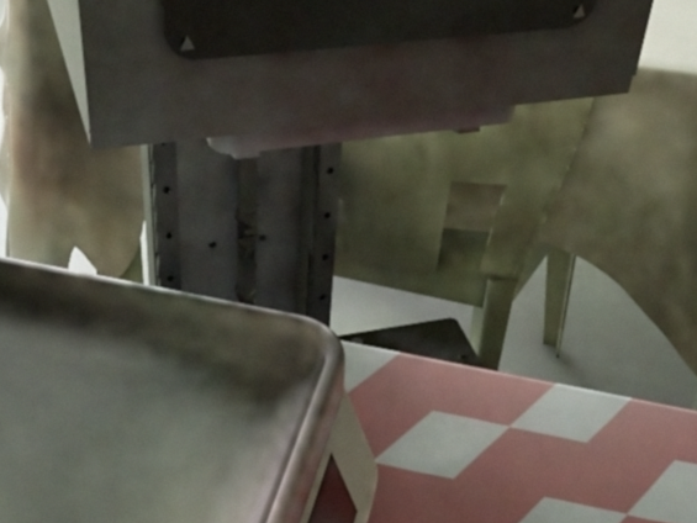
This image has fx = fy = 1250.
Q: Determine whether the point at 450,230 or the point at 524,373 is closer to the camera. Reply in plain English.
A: The point at 450,230 is in front.
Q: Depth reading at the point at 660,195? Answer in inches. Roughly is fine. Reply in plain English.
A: That's 47 inches.
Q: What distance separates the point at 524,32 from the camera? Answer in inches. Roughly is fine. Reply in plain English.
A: I'd say 23 inches.
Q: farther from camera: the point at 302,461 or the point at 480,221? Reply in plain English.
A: It's the point at 480,221.
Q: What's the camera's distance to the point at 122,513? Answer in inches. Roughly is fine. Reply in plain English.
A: Approximately 18 inches.
